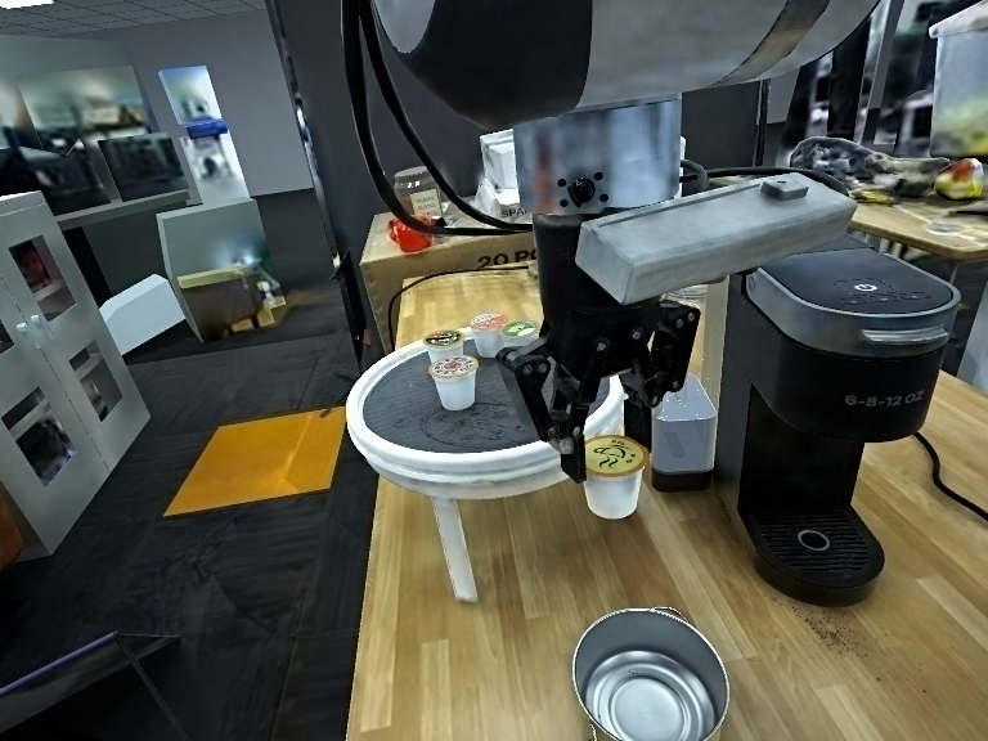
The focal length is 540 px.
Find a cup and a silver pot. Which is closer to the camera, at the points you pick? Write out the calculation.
Cup: at (616, 466), depth ≈ 36.2 cm
Silver pot: at (688, 697), depth ≈ 46.6 cm
Compare the depths: 36.2 < 46.6
Closer to the camera: cup
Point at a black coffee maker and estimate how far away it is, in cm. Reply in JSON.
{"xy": [793, 537], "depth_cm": 57.2}
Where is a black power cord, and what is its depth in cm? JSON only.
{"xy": [959, 499], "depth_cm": 60.9}
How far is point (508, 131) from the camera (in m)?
2.014
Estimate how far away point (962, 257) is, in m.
1.093
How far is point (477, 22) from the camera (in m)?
0.136
